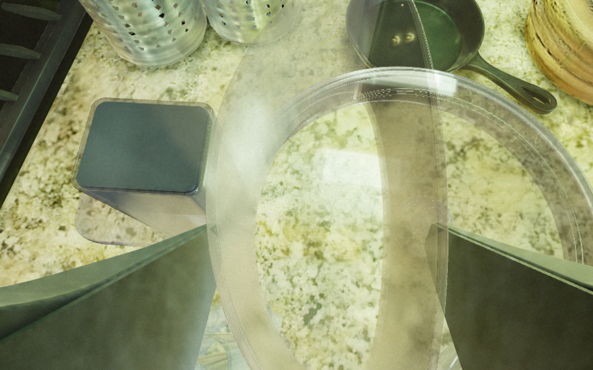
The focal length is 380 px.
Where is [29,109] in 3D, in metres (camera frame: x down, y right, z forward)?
(-0.084, -0.297, 0.435)

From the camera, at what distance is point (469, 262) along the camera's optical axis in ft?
0.29

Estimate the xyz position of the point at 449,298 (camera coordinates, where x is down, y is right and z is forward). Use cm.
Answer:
(3.1, 4.1, 10.2)

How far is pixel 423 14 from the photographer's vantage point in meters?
0.47

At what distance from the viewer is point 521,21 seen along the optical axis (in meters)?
0.46

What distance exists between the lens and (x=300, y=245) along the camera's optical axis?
379 millimetres

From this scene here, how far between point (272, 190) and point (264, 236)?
0.161ft

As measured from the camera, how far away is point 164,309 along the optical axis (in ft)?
0.26

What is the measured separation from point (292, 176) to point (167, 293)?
32.8 centimetres

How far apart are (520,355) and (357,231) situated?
12.25 inches

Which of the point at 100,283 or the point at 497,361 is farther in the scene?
the point at 497,361

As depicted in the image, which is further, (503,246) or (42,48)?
(42,48)

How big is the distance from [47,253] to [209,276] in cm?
36.4

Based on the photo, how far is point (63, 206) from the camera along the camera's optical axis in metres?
0.41

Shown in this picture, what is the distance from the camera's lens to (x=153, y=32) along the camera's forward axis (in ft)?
1.35

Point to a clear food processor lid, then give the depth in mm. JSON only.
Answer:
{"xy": [327, 67], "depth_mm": 175}

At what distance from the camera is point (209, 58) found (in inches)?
18.35

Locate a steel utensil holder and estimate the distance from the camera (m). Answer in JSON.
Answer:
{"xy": [150, 34], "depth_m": 0.412}

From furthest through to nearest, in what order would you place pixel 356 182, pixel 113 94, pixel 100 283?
pixel 113 94, pixel 356 182, pixel 100 283
